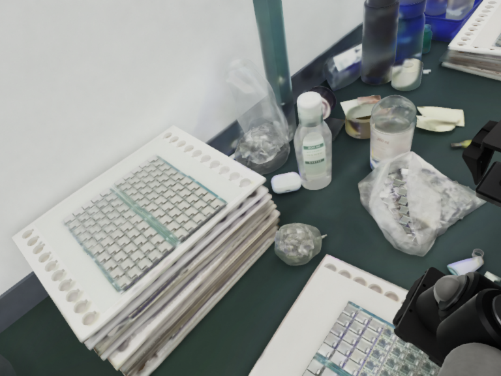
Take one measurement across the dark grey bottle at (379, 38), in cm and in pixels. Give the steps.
Actual size ~ 20.9 cm
Opposite edges: (378, 84), (381, 6)
Size in the image = sqrt((381 - 378)**2 + (84 - 6)**2) = 78 px
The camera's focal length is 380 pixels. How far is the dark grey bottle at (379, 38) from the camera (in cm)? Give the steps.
Depth = focal length * actual size / size in the image = 380 * 20.9 / 78 = 101.8 cm
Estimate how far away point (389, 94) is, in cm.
101.8
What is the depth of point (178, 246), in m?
0.595
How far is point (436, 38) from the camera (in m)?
1.143
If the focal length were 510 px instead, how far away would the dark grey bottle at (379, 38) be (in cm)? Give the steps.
Depth = focal length * actual size / size in the image = 510 * 20.9 / 78 = 136.7 cm
